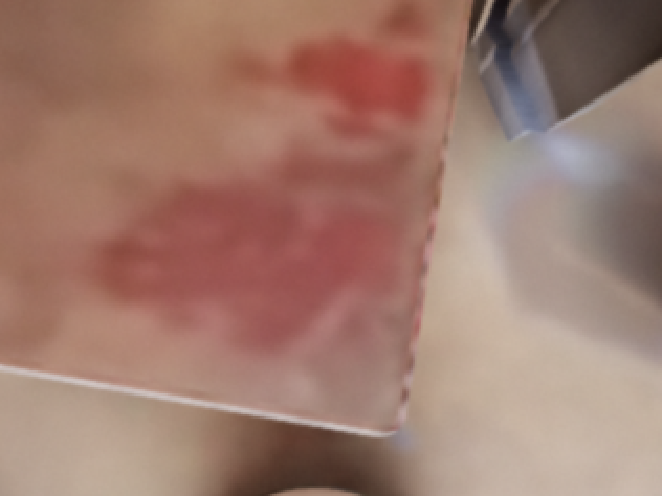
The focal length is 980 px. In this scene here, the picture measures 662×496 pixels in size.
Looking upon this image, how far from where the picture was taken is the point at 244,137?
18.1 centimetres

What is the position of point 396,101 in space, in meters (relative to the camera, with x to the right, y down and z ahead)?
(0.012, -0.027, 0.183)

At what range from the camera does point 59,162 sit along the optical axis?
0.179 metres

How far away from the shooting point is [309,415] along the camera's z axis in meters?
0.171

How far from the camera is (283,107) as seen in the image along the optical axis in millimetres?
182

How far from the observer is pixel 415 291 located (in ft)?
0.576

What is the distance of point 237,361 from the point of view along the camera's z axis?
0.172 metres

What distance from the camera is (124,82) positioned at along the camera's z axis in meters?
0.182

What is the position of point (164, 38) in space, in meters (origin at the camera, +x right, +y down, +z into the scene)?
(-0.031, -0.038, 0.184)

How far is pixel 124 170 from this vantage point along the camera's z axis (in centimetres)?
17.9

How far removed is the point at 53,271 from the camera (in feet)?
0.572

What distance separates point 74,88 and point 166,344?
1.99 inches

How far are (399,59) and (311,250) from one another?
39 millimetres

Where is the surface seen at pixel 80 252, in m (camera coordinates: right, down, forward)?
(-0.045, 0.001, 0.175)
